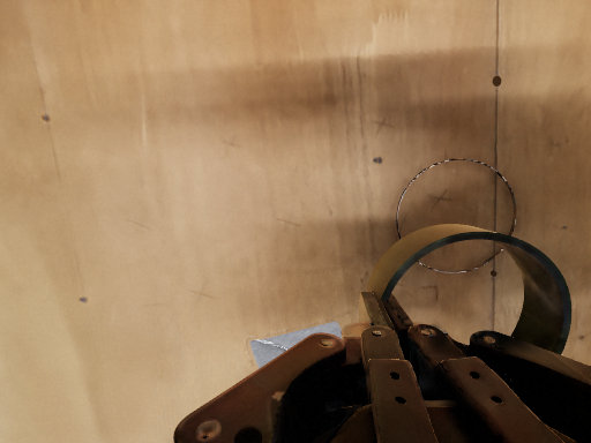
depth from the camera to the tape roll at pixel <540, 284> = 16.0 centimeters
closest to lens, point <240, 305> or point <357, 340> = point <357, 340>
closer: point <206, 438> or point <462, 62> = point <206, 438>
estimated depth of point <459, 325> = 25.8 centimeters
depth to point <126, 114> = 24.5 centimeters
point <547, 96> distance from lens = 22.6 centimeters
